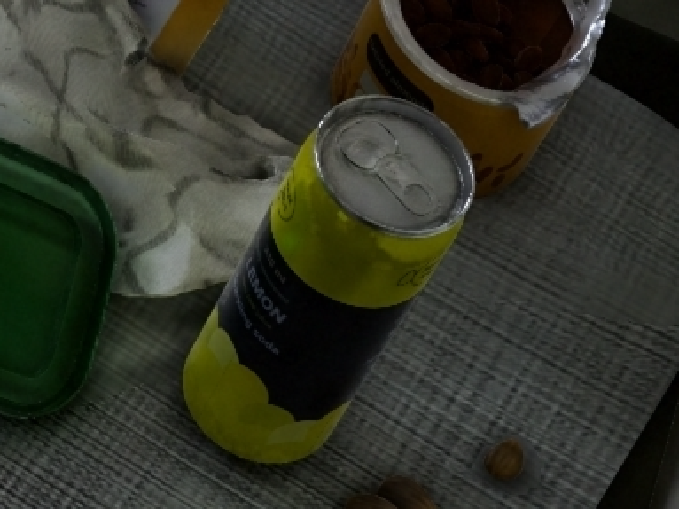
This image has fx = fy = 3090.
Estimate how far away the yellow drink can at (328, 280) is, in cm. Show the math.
Physical size ≈ 5.6 cm
Edges: (252, 239), (402, 321)
Size in pixels = √((402 − 252)² + (321 − 239)²) = 171 px
Depth = focal length × physical size / size in pixels = 3090 × 5.6 / 171 = 101.2 cm
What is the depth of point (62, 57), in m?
1.082
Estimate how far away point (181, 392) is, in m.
1.088
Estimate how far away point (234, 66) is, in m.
1.177
